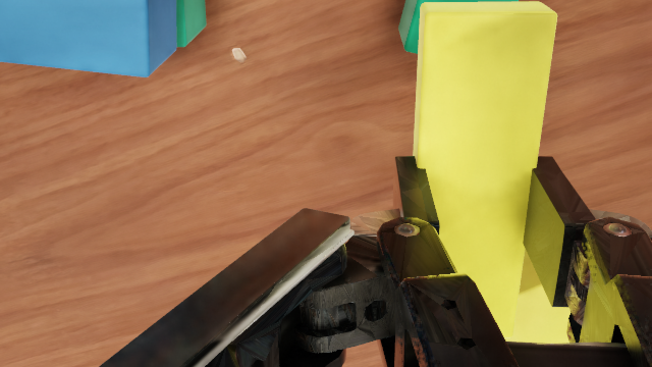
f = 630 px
The green arch block at (185, 14) vs the surface at (612, 343), which is nearer the lens?
the surface at (612, 343)
Where along the depth axis is the surface at (128, 284), counting from the camera?
about 10.6in
Which one is more in the foreground, the surface at (263, 17) or the surface at (587, 286)?
the surface at (587, 286)
how far apart the surface at (185, 87) and the green arch block at (185, 14)
about 1.7in
Estimate depth: the surface at (125, 76).
about 9.0in
